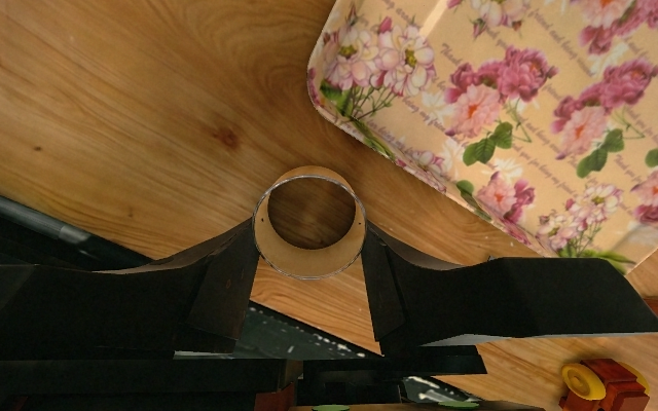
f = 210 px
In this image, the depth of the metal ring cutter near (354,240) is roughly 147mm.
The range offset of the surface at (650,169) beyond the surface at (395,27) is 37mm.
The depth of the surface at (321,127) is 141mm.
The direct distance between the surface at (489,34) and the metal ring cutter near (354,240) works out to 151mm.
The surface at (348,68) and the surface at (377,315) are 142mm apart.
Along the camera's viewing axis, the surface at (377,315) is 108mm out.
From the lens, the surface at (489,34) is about 125mm away.
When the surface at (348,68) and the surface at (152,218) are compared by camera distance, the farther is the surface at (152,218).
